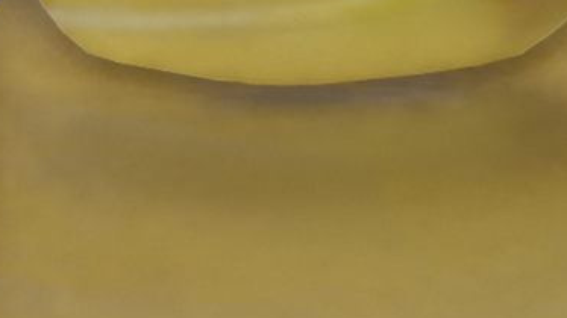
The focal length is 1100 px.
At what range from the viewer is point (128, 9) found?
13.7 centimetres

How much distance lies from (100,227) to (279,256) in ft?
0.07

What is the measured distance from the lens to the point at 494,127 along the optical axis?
13.4 centimetres

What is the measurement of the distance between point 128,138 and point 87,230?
17 mm

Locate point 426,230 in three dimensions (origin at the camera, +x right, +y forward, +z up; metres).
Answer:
(0.016, 0.123, -0.008)

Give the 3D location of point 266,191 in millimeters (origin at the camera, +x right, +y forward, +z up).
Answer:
(-2, 130, -4)

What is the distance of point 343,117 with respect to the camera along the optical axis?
0.14 m

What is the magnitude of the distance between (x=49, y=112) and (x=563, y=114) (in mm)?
63

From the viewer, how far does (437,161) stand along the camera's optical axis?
0.432 ft

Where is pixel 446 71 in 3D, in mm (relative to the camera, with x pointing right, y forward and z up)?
(21, 145, 11)

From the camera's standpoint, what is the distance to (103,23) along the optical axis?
13.9cm

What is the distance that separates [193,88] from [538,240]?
5.1 cm

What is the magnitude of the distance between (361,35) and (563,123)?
2.7 centimetres

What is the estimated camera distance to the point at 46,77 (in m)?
0.14

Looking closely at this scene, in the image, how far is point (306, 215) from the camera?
0.416 feet

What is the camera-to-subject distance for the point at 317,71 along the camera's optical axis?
5.59 inches

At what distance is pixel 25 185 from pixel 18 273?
1.4 centimetres

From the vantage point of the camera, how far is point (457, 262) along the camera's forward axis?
0.388 ft
